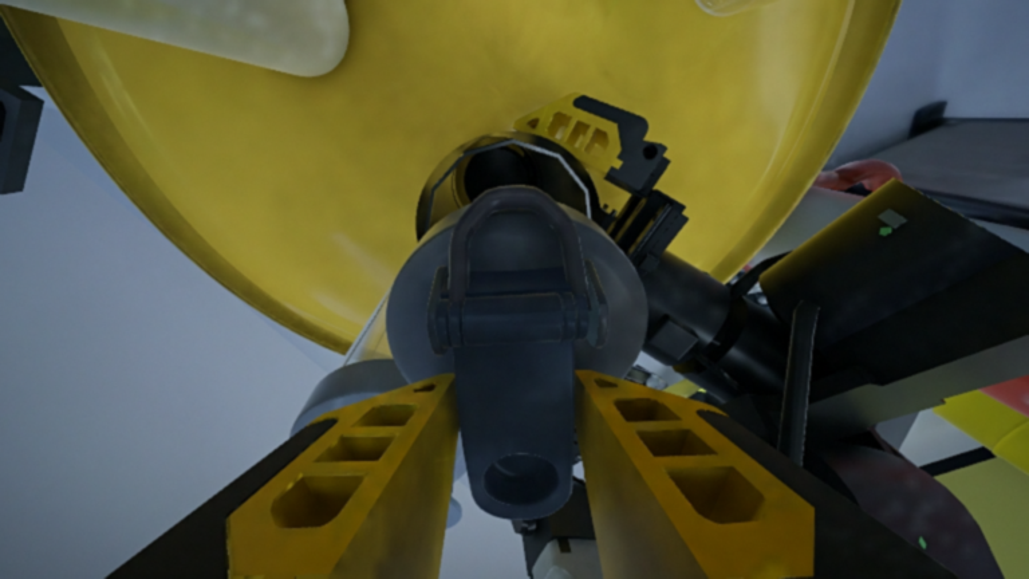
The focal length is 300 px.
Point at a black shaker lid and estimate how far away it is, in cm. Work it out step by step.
Position in the image: (548, 270)
Edges: (390, 290), (574, 381)
Apparent size = √((574 − 390)² + (381 − 290)²) = 205 px
Actual size ≈ 6.3 cm
Distance from the camera = focal length × actual size ÷ apparent size = 300 × 6.3 ÷ 205 = 9.2 cm
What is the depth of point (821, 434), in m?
0.15
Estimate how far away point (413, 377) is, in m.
0.11
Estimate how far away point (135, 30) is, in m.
0.10
